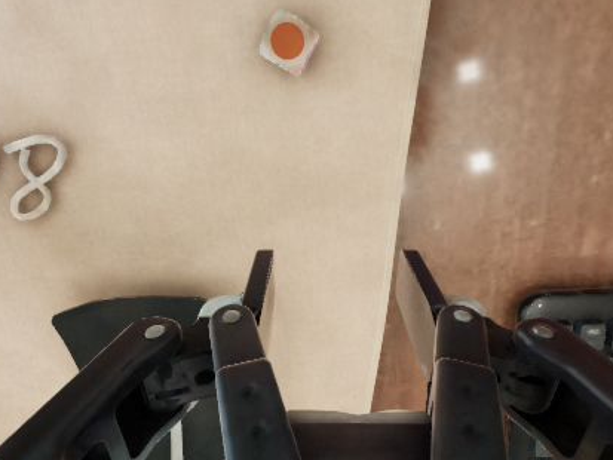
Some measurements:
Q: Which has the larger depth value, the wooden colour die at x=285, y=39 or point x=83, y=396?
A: the wooden colour die at x=285, y=39
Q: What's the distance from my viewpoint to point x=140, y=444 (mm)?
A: 93 mm
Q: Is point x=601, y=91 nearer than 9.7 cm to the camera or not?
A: no
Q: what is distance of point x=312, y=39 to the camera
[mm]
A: 163 mm
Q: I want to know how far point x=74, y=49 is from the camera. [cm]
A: 18.8 cm
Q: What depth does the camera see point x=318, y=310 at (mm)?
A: 233 mm
